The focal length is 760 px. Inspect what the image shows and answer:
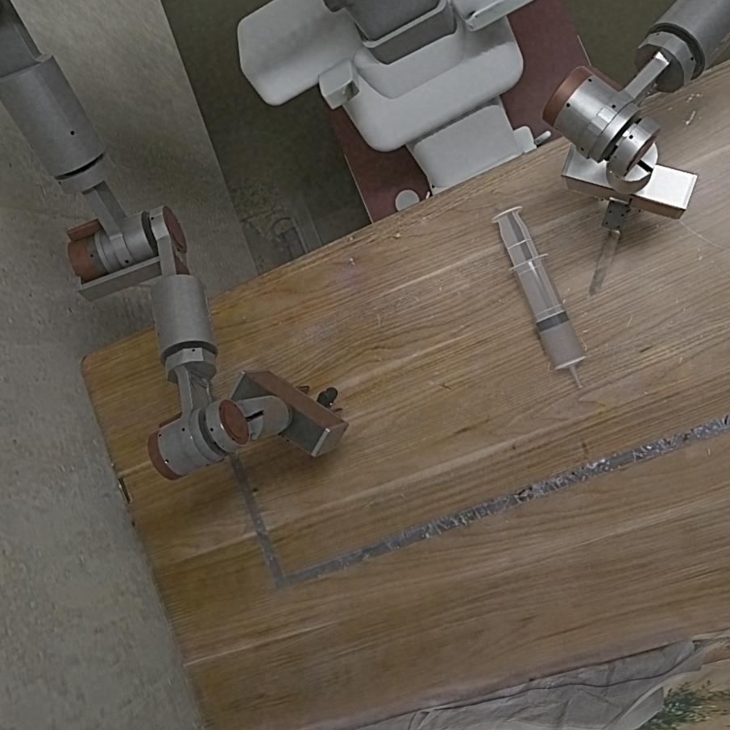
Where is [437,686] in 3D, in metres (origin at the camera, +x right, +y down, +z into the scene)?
(0.115, 0.503, 1.192)

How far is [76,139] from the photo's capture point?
94.4 cm

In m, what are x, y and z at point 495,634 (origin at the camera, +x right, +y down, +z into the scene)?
(0.200, 0.412, 1.161)

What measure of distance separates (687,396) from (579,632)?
385 millimetres

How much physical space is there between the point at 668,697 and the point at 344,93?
96.3 centimetres

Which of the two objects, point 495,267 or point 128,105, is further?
point 128,105

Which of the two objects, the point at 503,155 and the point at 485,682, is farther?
the point at 503,155

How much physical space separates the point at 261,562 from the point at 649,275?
0.763 m

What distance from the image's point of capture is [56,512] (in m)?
1.199

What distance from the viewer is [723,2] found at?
0.753 metres

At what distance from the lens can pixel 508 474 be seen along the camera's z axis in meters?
1.144

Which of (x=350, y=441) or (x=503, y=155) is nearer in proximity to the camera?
(x=350, y=441)

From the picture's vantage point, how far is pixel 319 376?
48.33 inches

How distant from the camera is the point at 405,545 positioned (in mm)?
1197

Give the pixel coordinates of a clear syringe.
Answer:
[542, 313]

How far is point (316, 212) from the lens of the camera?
213.6cm

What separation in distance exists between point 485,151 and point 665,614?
3.024 feet

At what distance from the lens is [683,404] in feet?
3.494
